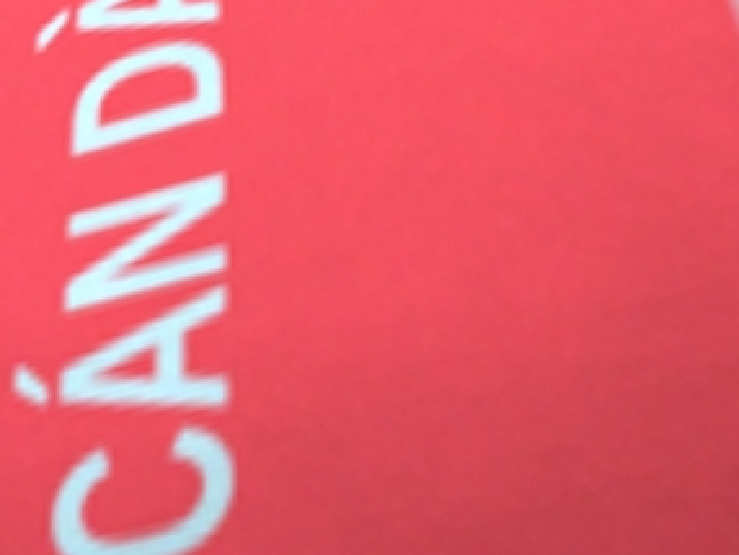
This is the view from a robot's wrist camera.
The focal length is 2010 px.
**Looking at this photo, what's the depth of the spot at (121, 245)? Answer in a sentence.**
I'd say 5.0 inches.

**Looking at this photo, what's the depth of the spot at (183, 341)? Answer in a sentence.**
I'd say 4.7 inches.

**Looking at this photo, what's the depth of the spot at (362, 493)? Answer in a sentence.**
I'd say 4.3 inches.

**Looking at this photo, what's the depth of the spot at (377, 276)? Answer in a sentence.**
I'd say 4.7 inches.

